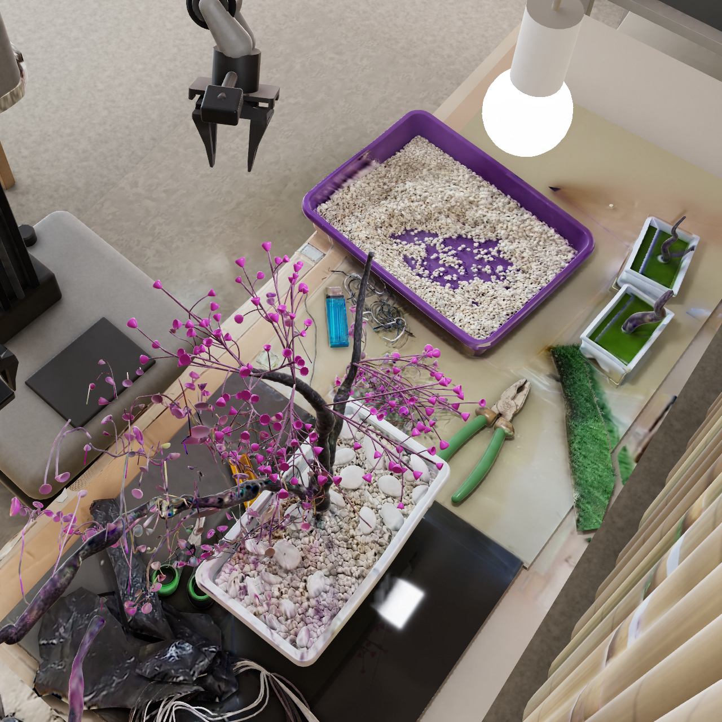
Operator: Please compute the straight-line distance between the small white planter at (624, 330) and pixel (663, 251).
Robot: approximately 0.4ft
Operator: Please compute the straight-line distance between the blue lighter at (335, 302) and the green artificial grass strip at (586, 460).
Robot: approximately 1.2ft
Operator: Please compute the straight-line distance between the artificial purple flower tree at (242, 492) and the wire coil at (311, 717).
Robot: approximately 1.0ft
